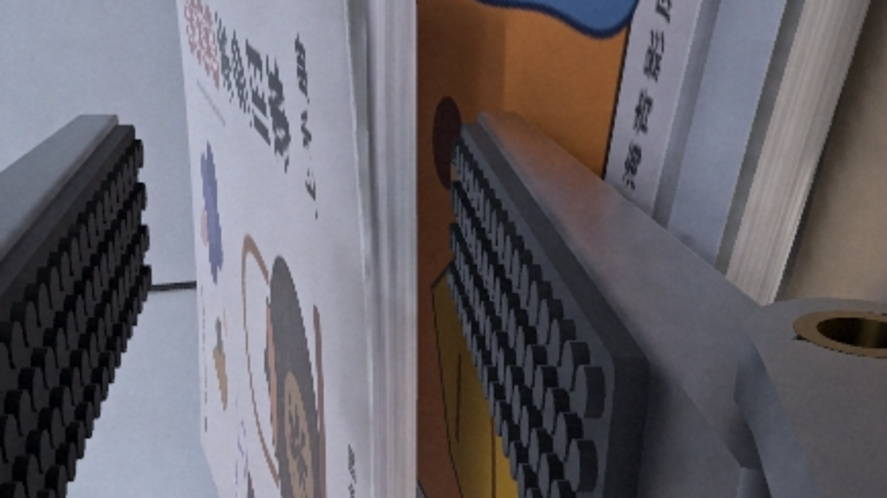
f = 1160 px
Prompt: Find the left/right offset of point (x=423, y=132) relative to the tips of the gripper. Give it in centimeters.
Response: Approximately 1.7 cm to the right.

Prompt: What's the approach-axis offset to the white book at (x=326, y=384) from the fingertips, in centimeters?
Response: 2.7 cm forward.

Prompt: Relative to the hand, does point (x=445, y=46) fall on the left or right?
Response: Going by the photo, right.

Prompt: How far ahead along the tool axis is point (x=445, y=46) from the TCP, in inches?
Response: That'd be 1.0 in.

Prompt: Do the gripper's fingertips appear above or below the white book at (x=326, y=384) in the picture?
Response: In the picture, the gripper's fingertips are above the white book at (x=326, y=384).

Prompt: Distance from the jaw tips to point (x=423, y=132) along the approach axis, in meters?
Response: Still 0.033 m.

